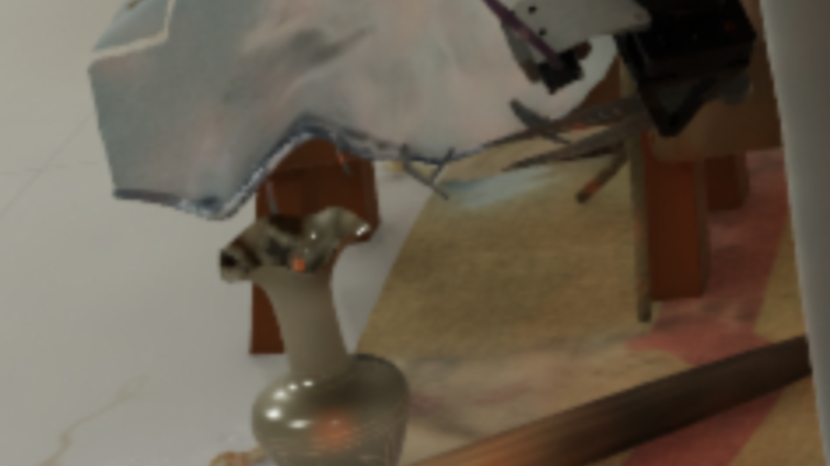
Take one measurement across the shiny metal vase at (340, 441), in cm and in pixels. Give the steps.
Real span ≈ 7.4 cm
Edges: (270, 457), (406, 427)
Span in the image = √((406 − 270)² + (457 − 427)²) = 139 px
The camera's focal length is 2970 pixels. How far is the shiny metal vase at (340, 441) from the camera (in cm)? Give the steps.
Depth = focal length × real span ÷ span in the image = 2970 × 7.4 ÷ 139 = 158.1 cm
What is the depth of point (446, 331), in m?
2.00
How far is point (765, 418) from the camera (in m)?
1.77
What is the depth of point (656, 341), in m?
1.90
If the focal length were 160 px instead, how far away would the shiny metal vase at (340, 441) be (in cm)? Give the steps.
Depth = focal length × real span ÷ span in the image = 160 × 7.4 ÷ 139 = 8.5 cm
